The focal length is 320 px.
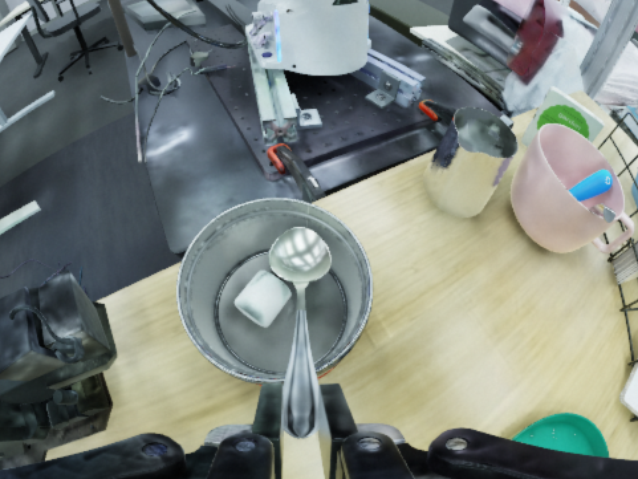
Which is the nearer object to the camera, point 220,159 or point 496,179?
point 496,179

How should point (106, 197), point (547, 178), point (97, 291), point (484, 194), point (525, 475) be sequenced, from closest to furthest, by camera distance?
point (525, 475), point (547, 178), point (484, 194), point (97, 291), point (106, 197)

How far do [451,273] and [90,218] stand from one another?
1432 millimetres

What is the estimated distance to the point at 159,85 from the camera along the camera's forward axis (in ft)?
1.53

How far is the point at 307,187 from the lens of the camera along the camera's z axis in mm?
327

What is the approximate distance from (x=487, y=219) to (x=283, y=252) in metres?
0.23

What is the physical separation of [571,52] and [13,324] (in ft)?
3.32

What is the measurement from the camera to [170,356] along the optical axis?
8.86 inches

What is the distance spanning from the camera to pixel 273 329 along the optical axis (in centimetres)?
21.7

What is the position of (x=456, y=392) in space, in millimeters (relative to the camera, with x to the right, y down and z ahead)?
(115, 125, 222)

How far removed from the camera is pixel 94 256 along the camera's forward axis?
3.460 feet

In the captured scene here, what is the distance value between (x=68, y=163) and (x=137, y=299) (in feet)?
5.45

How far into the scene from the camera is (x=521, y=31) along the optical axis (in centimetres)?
58.7

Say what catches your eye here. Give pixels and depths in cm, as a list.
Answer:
- round steel spoon (292,256): 20.9 cm
- metal jug (483,137): 29.0 cm
- large pink cup (547,220): 24.9 cm
- marshmallow (255,296): 20.0 cm

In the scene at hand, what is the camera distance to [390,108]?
43.9cm

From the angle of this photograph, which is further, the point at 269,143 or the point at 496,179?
the point at 269,143

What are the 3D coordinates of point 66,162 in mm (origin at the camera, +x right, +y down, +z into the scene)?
(-1380, -416, 1303)

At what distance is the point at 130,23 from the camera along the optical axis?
2.052 ft
